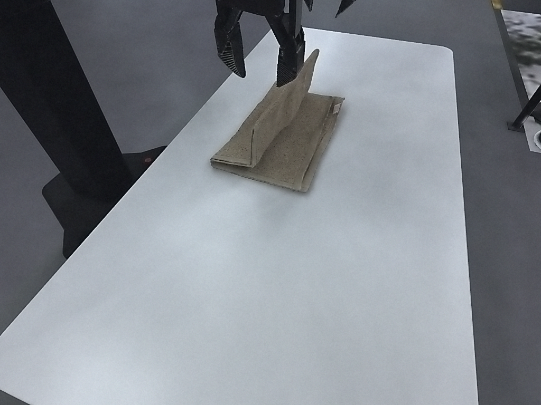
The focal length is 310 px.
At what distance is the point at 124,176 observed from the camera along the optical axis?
1.196 m

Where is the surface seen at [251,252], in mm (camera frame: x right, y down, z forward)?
(-30, 81, 497)

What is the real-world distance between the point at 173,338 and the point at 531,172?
7.035ft

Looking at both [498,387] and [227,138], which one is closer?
[227,138]

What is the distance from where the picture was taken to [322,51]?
0.972 m

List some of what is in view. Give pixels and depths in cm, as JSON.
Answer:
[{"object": "brown towel", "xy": [283, 155], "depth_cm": 62.9}]

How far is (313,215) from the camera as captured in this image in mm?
547

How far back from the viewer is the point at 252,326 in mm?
422

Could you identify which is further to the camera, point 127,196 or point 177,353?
point 127,196

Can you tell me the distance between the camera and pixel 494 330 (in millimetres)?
1190

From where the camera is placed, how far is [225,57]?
42.0 cm

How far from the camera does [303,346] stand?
406 mm

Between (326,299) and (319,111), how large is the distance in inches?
18.21

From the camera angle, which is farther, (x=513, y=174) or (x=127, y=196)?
(x=513, y=174)

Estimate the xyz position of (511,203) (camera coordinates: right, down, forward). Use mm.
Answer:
(1257, 4, 1616)

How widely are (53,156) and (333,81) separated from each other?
0.948 metres

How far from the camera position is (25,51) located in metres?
0.748

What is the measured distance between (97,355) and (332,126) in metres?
0.603
